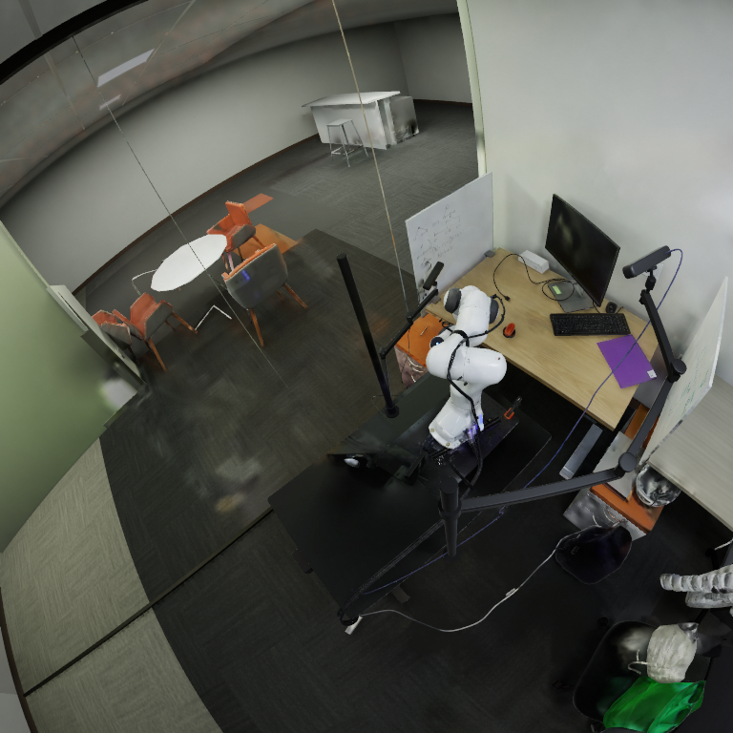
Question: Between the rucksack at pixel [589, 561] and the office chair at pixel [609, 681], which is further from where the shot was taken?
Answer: the rucksack

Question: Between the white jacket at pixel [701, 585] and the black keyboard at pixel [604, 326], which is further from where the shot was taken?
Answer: the black keyboard

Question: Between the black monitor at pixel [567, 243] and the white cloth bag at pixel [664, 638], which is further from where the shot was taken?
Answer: the black monitor

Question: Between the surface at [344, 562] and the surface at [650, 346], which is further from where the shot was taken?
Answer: the surface at [650, 346]

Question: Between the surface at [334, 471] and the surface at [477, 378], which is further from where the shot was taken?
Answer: the surface at [334, 471]

